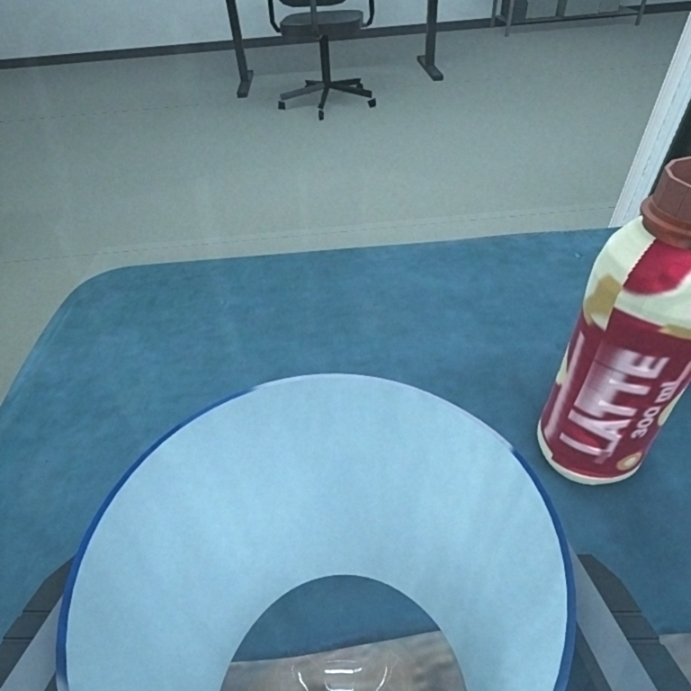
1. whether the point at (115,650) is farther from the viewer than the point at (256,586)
No.
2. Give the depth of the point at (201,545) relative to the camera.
Around 8.7 centimeters.
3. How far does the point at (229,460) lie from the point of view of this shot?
Around 8.4 centimeters.
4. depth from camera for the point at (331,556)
Around 12.2 centimeters.
